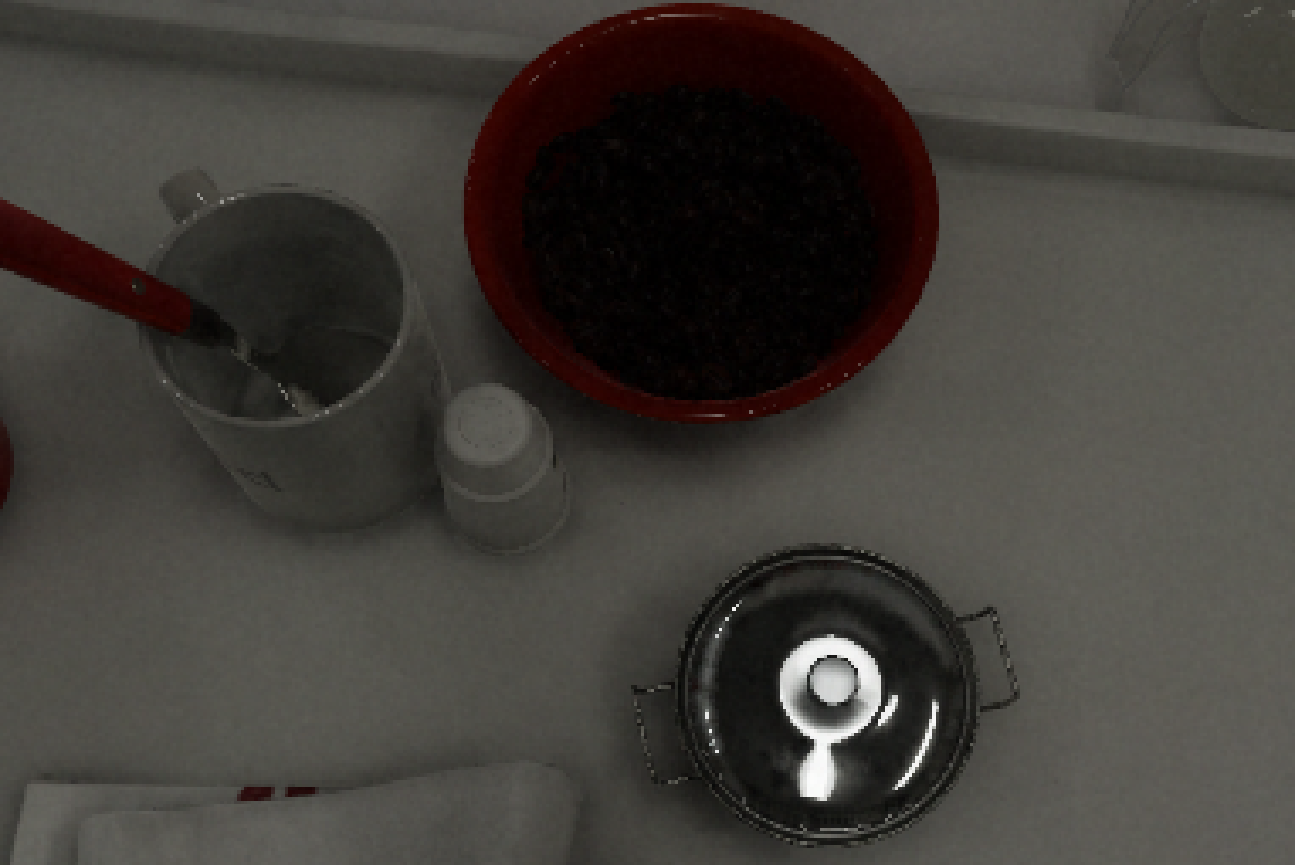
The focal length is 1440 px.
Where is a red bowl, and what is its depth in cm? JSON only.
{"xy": [567, 93], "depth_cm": 51.7}
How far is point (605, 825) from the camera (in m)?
0.483
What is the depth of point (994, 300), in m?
0.551
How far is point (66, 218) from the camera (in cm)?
53.8
